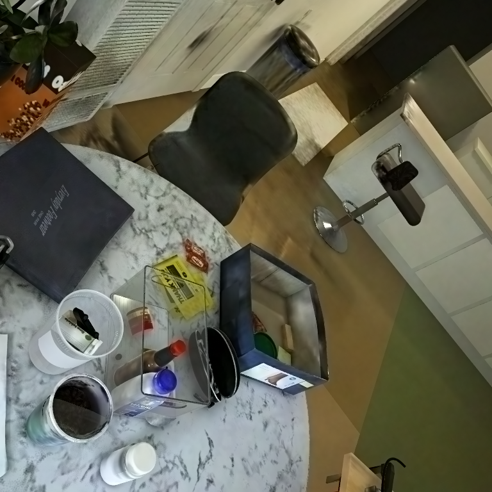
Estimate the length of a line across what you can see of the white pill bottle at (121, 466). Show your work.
Real span ≈ 5.1 cm
Opposite edges: (117, 450), (126, 481)
Apparent span = √((126 − 117)² + (481 − 450)²) = 32 px
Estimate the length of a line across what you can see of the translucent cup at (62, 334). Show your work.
Real span ≈ 16.2 cm
Opposite edges: (28, 348), (119, 311)
Apparent span = √((119 − 28)² + (348 − 311)²) = 98 px
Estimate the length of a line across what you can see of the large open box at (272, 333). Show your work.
Real span ≈ 35.7 cm
Opposite edges: (266, 251), (277, 388)
Apparent span = √((277 − 266)² + (388 − 251)²) = 137 px
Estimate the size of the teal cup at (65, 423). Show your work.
Real span ≈ 12.4 cm
Opposite edges: (45, 446), (103, 383)
Apparent span = √((103 − 45)² + (446 − 383)²) = 86 px
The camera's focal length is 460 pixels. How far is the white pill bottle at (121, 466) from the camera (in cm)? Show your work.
Distance from the camera = focal length × real span ÷ apparent span = 460 × 5.1 ÷ 32 = 73.3 cm
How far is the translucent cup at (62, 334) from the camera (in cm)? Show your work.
Distance from the camera = focal length × real span ÷ apparent span = 460 × 16.2 ÷ 98 = 76.0 cm
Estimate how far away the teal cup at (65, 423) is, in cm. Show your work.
Distance from the camera = focal length × real span ÷ apparent span = 460 × 12.4 ÷ 86 = 66.3 cm
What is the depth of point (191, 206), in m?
1.297
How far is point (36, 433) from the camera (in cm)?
69.1
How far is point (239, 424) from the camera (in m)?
1.044
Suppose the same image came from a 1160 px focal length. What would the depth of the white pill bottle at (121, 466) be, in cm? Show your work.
Distance from the camera = focal length × real span ÷ apparent span = 1160 × 5.1 ÷ 32 = 184.9 cm
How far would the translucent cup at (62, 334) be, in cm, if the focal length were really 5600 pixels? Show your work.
Distance from the camera = focal length × real span ÷ apparent span = 5600 × 16.2 ÷ 98 = 925.7 cm
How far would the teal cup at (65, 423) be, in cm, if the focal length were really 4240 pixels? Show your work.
Distance from the camera = focal length × real span ÷ apparent span = 4240 × 12.4 ÷ 86 = 611.3 cm
